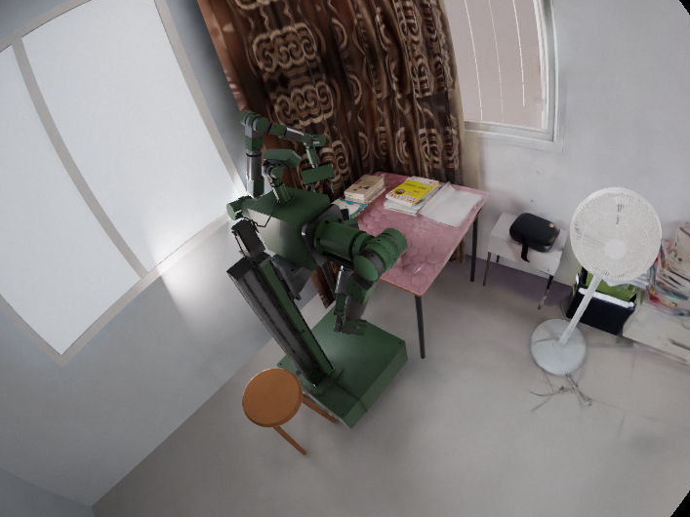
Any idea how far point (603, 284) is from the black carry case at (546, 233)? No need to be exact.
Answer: 46 cm
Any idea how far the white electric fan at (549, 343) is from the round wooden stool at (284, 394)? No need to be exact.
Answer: 146 cm
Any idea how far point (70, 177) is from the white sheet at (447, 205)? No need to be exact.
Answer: 182 cm
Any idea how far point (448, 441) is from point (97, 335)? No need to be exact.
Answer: 184 cm
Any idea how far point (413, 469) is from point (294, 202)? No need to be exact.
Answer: 134 cm
